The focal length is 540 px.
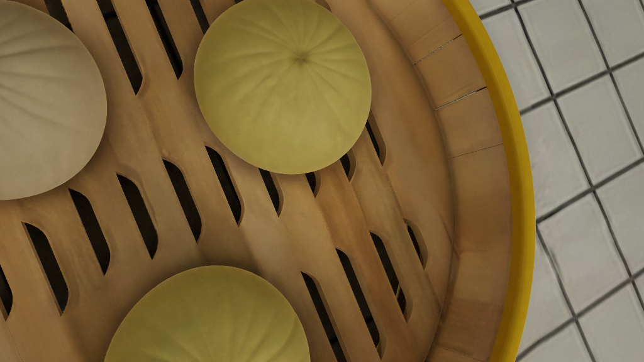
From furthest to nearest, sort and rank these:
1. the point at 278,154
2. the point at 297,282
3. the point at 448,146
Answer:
the point at 448,146
the point at 297,282
the point at 278,154

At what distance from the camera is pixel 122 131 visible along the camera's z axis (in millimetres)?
163

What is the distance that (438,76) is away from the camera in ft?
0.622

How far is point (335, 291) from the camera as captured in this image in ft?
0.589

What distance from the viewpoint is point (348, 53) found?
0.508 feet

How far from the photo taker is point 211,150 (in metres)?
0.198

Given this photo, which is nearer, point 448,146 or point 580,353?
point 448,146

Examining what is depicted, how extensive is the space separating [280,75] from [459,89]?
69 mm

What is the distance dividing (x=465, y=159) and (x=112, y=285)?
0.402 feet

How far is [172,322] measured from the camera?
0.430ft

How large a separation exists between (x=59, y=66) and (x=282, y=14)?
5.9 centimetres

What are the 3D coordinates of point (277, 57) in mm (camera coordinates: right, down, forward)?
(-12, -33, 144)

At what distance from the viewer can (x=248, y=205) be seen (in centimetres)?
17.3

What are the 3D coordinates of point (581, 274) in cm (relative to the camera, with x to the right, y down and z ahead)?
(12.0, 4.3, 24.8)

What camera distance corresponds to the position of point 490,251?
0.177 meters

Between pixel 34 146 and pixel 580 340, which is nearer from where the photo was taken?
pixel 34 146

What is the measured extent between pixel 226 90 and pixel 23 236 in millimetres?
70

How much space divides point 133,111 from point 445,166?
0.110 m

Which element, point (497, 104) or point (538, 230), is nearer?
point (497, 104)

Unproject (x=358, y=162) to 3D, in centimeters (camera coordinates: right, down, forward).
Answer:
(1.3, -0.6, 18.8)

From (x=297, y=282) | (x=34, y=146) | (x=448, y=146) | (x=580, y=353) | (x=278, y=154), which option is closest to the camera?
(x=34, y=146)

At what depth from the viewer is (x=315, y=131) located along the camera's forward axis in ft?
0.495

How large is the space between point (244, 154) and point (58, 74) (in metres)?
0.053
